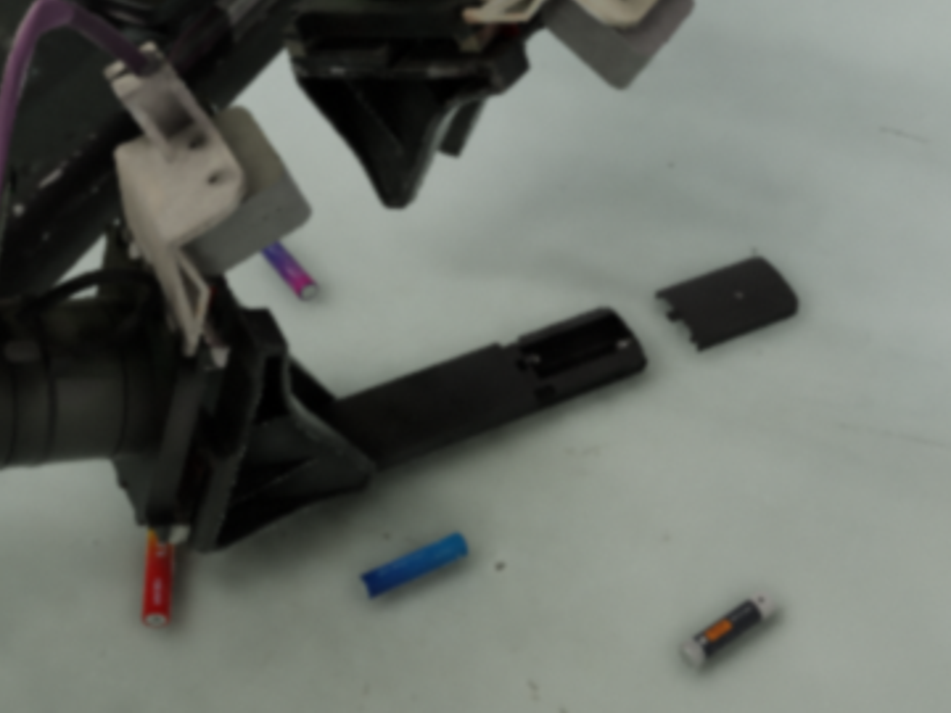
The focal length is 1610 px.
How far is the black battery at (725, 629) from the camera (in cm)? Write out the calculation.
Actual size ~ 4.4 cm
Opposite edges: (682, 660), (771, 598)
Size in pixels = sqrt((771 - 682)**2 + (660 - 598)**2) = 108 px
Distance = focal length * actual size / size in pixels = 1610 * 4.4 / 108 = 65.6 cm
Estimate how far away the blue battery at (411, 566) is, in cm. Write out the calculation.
Actual size ~ 4.5 cm
Opposite edges: (362, 588), (467, 542)
Size in pixels = sqrt((467 - 362)**2 + (588 - 542)**2) = 115 px
Distance = focal length * actual size / size in pixels = 1610 * 4.5 / 115 = 63.0 cm
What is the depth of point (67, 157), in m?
0.771
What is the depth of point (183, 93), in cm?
51.4
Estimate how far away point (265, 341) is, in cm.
54.1
